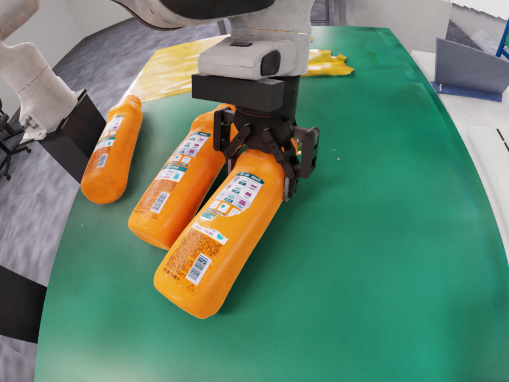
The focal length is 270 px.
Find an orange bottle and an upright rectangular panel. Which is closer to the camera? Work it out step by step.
Orange bottle: at (223, 238), depth ≈ 29.6 cm
Upright rectangular panel: at (480, 78), depth ≈ 45.1 cm
Comparison: 29.6 < 45.1
Closer to the camera: orange bottle
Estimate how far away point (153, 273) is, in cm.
36.9
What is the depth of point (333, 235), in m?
0.36
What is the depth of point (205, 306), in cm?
27.6
